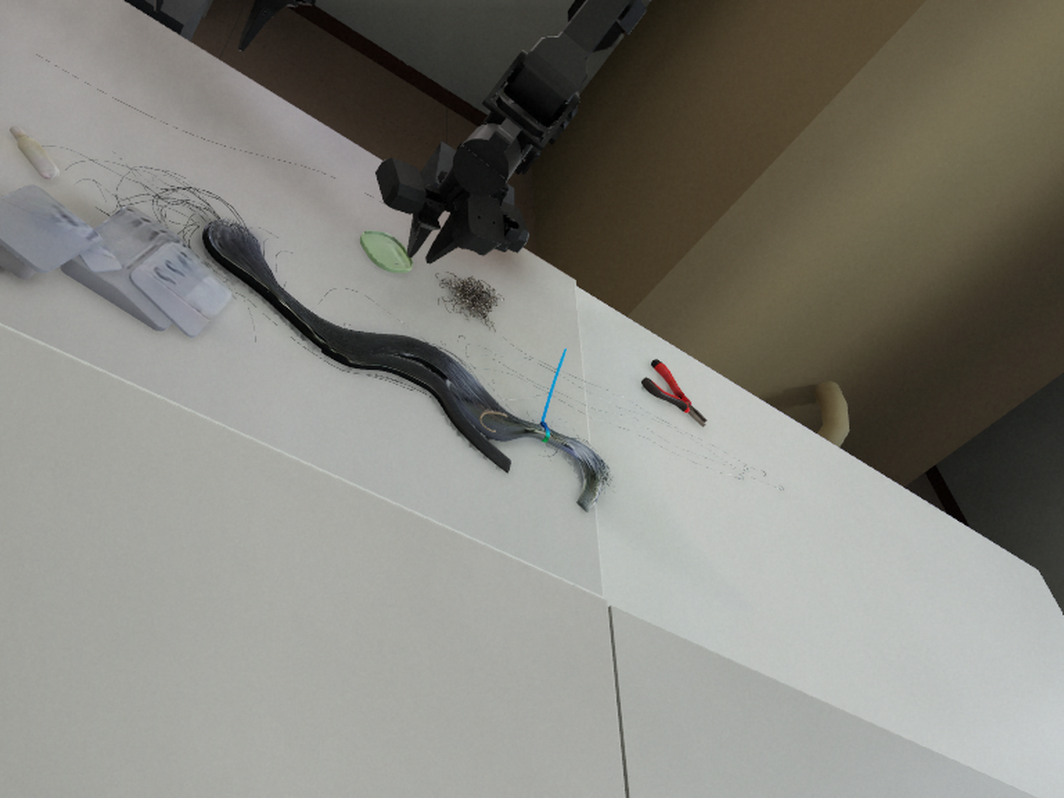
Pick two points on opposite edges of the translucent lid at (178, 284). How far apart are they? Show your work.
True size ~ 7.5 cm
Edge pixels: (150, 256), (212, 318)
Size in the image = sqrt((212 - 150)**2 + (318 - 256)**2) = 88 px
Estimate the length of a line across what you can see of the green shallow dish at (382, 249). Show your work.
True size ~ 7.1 cm
Edge pixels: (361, 235), (411, 268)
Size in the image = sqrt((411 - 361)**2 + (268 - 235)**2) = 60 px
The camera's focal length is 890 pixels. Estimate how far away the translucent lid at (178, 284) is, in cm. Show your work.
Distance from the camera = focal length * true size / size in the image = 890 * 7.5 / 88 = 75.9 cm
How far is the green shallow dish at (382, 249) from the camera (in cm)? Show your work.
Distance from the camera = focal length * true size / size in the image = 890 * 7.1 / 60 = 105.3 cm
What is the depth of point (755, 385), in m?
2.493
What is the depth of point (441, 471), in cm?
88.3
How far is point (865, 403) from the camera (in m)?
2.548
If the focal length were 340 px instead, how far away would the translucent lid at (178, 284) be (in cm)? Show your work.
Distance from the camera = focal length * true size / size in the image = 340 * 7.5 / 88 = 29.0 cm
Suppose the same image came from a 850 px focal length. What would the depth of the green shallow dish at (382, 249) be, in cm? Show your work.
Distance from the camera = focal length * true size / size in the image = 850 * 7.1 / 60 = 100.6 cm
